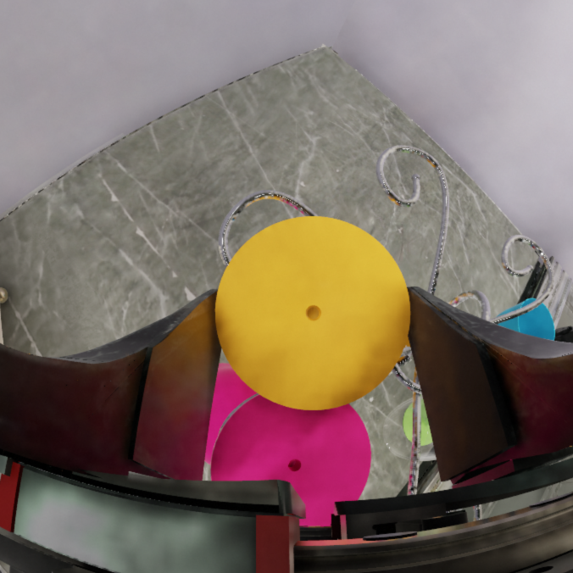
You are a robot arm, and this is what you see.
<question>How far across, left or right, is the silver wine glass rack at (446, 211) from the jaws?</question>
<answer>9.0cm to the right, roughly.</answer>
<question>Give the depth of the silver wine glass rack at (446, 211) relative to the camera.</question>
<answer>Estimated at 23.7cm.</answer>
